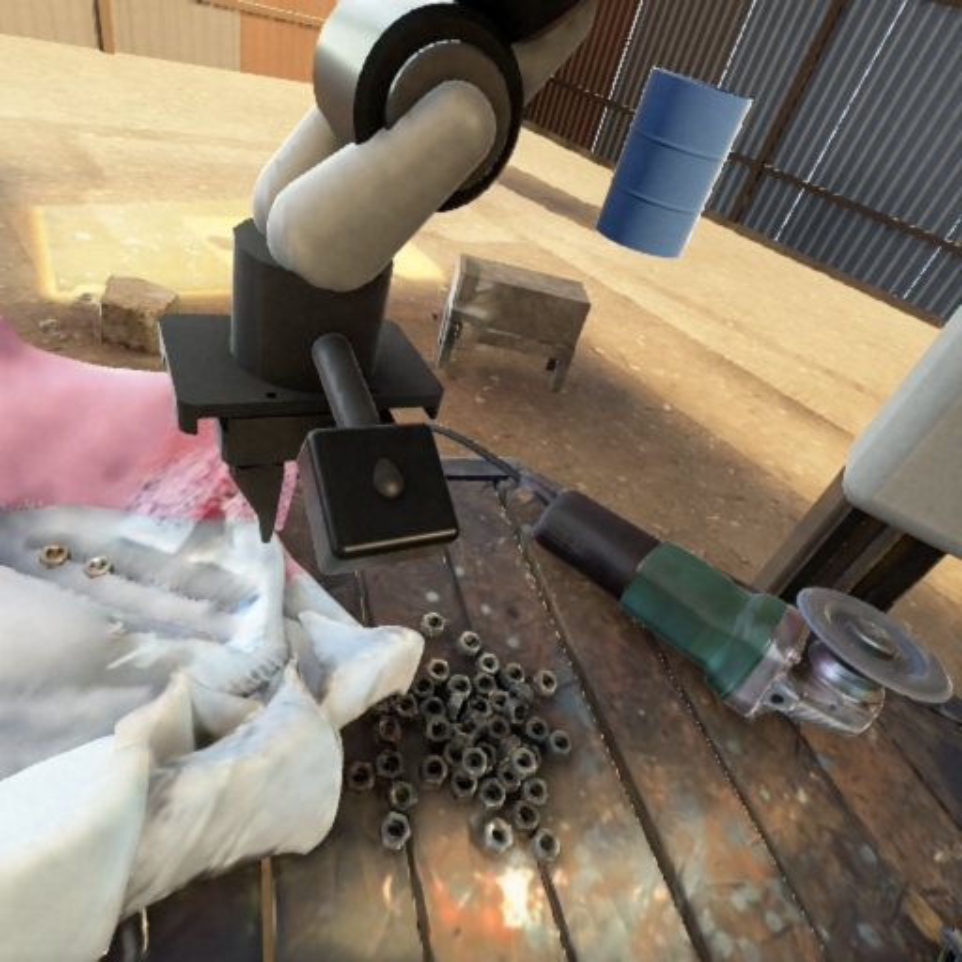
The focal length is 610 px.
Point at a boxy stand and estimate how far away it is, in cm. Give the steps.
Pixel: (500, 305)
Opposite edges: (445, 310), (576, 341)
Apparent span = √((576 − 445)² + (341 − 310)²) = 135 px
Physical span ≈ 42.0 cm
Distance from the camera = focal length × physical span / apparent span = 610 × 42.0 / 135 = 189.8 cm
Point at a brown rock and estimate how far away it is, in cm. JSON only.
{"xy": [134, 318], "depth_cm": 158.9}
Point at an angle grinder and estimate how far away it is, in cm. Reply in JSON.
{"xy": [835, 671], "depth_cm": 34.0}
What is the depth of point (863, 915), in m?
0.308
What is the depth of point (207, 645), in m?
0.293
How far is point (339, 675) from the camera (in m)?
0.270
